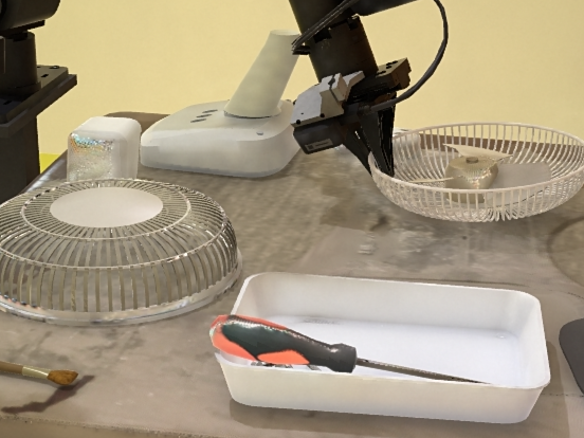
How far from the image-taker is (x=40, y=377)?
81.3cm

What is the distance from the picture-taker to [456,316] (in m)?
0.884

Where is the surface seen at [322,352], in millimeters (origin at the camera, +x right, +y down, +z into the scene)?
(20, 86, 781)

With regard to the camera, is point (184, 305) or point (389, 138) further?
point (389, 138)

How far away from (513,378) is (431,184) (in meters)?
0.375

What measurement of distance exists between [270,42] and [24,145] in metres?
0.327

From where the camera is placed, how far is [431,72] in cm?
103.9

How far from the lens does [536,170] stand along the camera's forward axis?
43.05 inches

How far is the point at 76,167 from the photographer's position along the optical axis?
1.097 m

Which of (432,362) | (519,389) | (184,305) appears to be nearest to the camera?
(519,389)

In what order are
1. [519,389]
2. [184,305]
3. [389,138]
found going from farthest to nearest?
[389,138] → [184,305] → [519,389]

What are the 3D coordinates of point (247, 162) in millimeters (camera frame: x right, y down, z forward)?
(-43, -55, 1177)

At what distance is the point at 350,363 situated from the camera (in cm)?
78.0

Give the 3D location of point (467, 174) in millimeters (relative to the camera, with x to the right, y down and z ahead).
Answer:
(160, -41, 1100)

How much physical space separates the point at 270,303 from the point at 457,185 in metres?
0.283

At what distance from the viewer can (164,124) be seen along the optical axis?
1.261 meters

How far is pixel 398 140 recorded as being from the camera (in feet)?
4.091

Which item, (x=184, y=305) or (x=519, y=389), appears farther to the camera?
(x=184, y=305)

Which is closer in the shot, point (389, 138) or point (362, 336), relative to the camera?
point (362, 336)

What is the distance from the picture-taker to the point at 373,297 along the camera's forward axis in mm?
891

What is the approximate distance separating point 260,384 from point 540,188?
403 mm

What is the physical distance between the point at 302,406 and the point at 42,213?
29.5cm

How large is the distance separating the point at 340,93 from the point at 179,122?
0.894 feet
